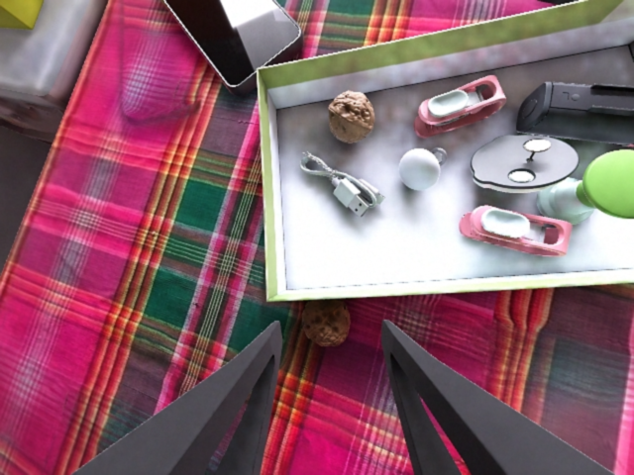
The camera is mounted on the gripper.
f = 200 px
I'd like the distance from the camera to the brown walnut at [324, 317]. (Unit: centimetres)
11.9 centimetres
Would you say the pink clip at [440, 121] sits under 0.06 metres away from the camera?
No
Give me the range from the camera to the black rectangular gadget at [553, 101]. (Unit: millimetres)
116 millimetres
